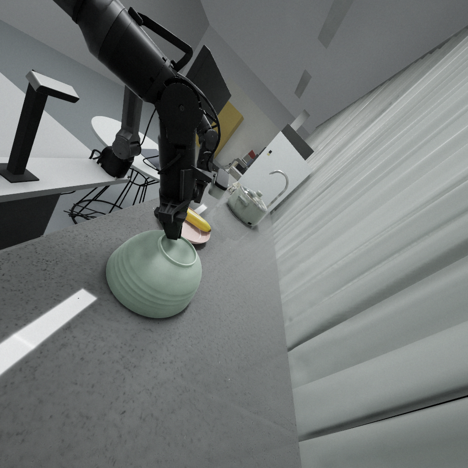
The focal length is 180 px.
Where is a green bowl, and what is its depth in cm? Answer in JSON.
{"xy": [153, 273], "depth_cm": 30.2}
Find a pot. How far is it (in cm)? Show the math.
Pixel: (247, 208)
Opposite edges: (230, 192), (259, 221)
Size in the image = √((259 − 230)² + (221 − 192)²) = 41 px
True size ≈ 25.4 cm
Distance from the camera = focal length × true size / size in the image = 180 × 25.4 / 41 = 111.5 cm
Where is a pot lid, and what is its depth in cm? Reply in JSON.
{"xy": [251, 194], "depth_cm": 104.5}
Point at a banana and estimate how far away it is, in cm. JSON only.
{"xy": [199, 223], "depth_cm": 61.7}
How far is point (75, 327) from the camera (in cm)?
24.6
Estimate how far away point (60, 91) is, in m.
0.355
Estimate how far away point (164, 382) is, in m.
0.274
